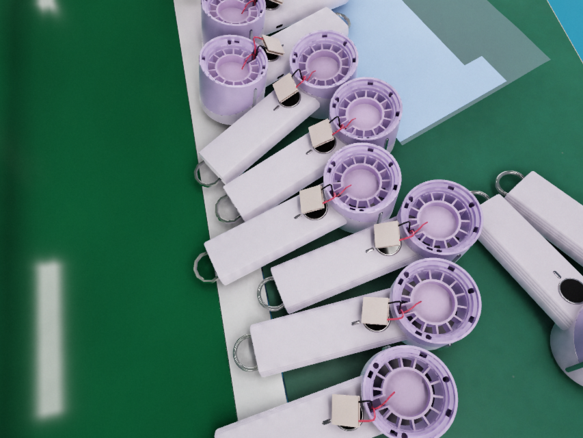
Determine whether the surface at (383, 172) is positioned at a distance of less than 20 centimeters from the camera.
no
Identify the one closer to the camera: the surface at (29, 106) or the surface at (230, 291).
the surface at (230, 291)
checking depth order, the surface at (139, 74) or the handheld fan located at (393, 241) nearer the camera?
the handheld fan located at (393, 241)
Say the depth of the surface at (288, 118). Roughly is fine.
42 centimeters
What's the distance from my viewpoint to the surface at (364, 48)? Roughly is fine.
49 centimeters
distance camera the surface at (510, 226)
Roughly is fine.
39 centimeters
